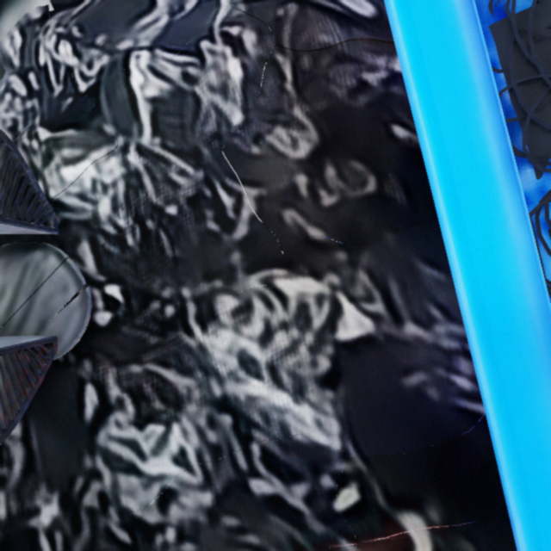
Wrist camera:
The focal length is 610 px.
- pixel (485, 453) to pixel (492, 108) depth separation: 0.10 metres.
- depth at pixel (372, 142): 0.20 metres.
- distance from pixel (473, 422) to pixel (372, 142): 0.10 metres.
